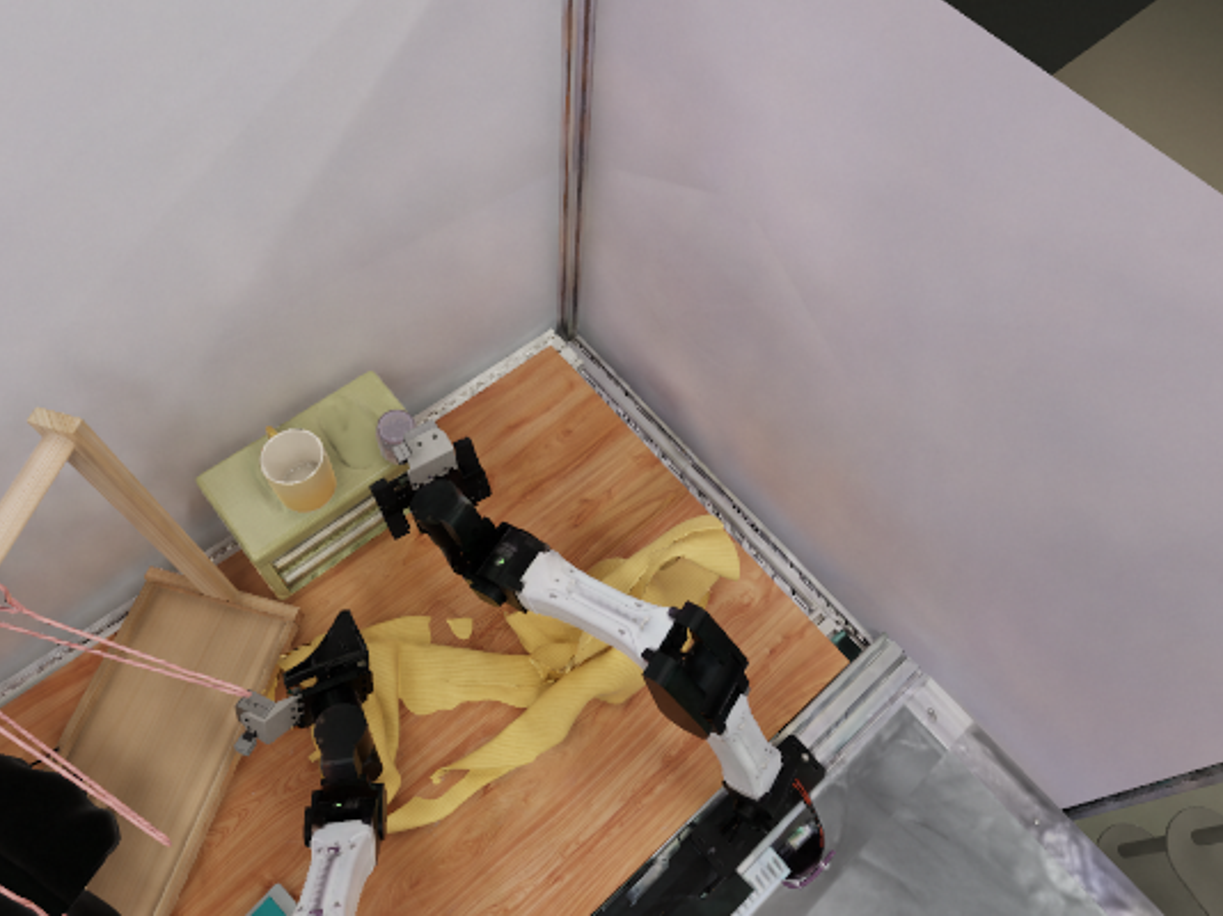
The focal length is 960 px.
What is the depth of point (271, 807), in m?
1.247
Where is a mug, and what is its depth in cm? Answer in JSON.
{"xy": [296, 470], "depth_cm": 130.0}
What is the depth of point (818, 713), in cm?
137.5
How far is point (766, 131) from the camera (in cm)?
102.1
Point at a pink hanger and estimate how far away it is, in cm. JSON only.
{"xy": [145, 825], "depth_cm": 92.1}
